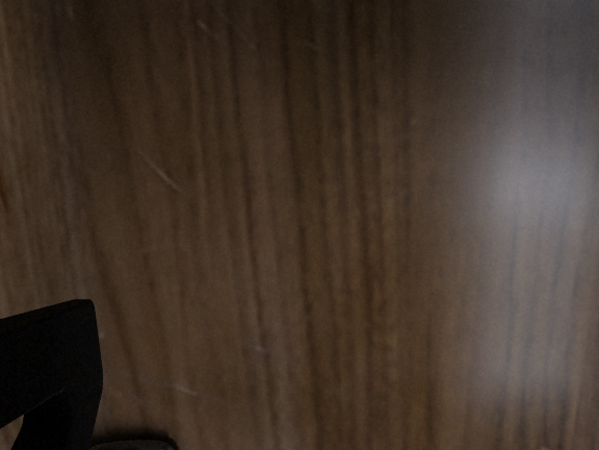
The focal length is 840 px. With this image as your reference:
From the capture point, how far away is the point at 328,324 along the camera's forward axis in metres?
0.242

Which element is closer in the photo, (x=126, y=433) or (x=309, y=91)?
(x=309, y=91)

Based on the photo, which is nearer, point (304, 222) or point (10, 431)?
point (304, 222)

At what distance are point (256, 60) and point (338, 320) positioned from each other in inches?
3.02

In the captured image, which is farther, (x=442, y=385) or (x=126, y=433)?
(x=126, y=433)

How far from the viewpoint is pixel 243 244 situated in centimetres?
23.7

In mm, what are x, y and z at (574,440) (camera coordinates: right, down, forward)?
(81, 63, 244)

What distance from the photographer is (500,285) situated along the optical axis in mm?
230

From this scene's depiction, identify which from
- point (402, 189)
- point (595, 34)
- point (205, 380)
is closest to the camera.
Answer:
point (595, 34)

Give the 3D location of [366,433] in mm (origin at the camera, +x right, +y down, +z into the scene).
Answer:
(20, 63, 253)

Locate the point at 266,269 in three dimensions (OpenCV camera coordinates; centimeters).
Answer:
(-0.9, 1.3, 23.9)

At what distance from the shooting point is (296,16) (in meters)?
0.212

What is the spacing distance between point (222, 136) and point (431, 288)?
0.233 feet

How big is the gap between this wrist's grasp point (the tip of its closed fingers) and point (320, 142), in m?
0.111

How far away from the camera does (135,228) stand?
9.45 inches

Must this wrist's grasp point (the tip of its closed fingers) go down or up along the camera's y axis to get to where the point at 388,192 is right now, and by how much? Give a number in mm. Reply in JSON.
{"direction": "up", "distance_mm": 25}

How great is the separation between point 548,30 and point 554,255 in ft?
0.197

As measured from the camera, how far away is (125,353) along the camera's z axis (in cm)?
25.5

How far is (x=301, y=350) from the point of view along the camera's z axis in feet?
0.808

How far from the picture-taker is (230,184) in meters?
0.231

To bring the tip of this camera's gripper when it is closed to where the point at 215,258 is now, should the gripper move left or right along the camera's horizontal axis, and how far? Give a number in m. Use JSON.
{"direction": "left", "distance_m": 0.040}

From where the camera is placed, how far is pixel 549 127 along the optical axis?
21.3 centimetres

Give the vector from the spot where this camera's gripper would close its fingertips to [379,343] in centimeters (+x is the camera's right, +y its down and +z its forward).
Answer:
(0.7, 1.8, 12.2)

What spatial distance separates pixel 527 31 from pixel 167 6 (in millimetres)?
91

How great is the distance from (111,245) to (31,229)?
0.024 metres

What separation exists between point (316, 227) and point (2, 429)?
12.5cm

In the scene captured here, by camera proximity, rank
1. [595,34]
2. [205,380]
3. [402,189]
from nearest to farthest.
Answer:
[595,34] < [402,189] < [205,380]
